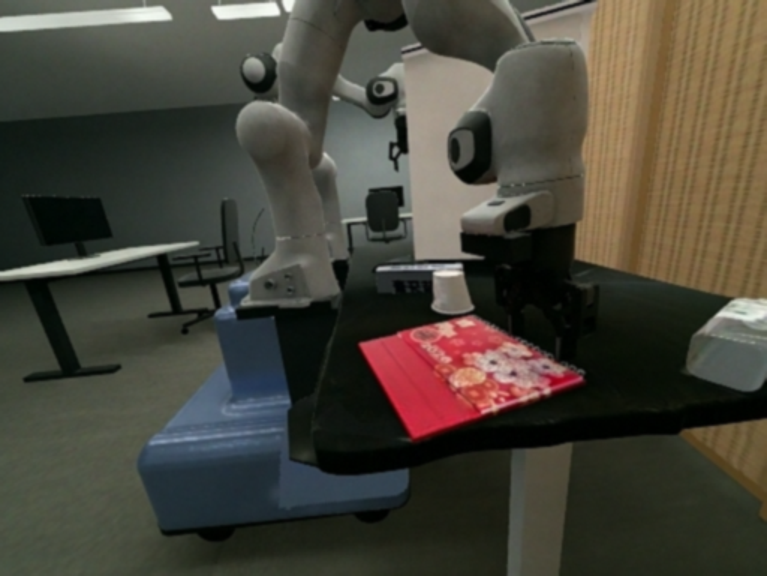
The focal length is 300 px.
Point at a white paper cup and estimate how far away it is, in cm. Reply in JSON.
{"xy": [456, 288], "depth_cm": 55.2}
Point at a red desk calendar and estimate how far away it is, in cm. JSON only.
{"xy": [424, 377], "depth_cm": 36.0}
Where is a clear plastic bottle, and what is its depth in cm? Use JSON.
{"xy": [742, 338], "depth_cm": 29.2}
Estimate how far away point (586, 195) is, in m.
1.381
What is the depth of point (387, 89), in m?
0.997
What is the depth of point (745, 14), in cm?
81.1
